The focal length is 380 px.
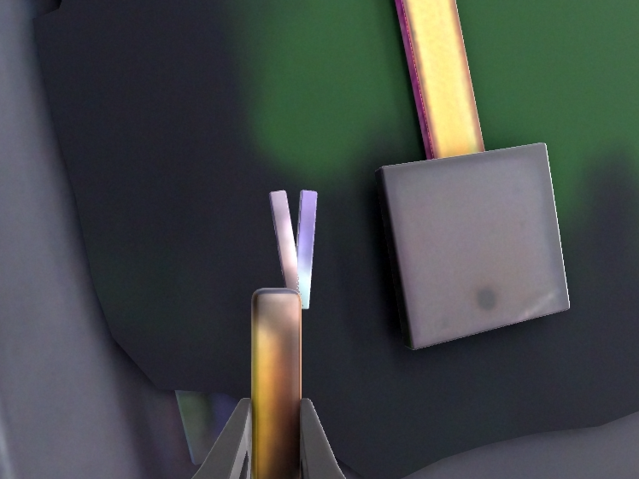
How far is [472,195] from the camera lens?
0.209m

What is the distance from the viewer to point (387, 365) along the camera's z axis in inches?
8.20

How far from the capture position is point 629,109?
262mm

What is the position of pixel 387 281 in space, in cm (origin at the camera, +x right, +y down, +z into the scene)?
(3.7, 2.4, 21.2)

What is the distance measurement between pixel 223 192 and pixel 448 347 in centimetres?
15.3

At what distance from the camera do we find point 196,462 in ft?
0.591

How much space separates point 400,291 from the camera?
0.643ft

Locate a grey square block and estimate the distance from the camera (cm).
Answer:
[447, 222], 20.3 cm

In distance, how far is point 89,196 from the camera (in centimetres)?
17.5

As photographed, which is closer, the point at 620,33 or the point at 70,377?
the point at 70,377

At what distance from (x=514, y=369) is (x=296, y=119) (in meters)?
0.193

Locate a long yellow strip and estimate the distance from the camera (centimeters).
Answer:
(457, 106), 22.0 centimeters

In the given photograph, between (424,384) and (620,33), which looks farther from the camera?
(620,33)

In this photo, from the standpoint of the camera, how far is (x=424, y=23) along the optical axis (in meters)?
0.218

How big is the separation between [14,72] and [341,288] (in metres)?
0.193

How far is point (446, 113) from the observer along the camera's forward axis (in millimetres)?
218

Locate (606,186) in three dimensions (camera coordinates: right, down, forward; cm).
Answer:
(18.0, -3.2, 25.4)

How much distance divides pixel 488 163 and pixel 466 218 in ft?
0.106
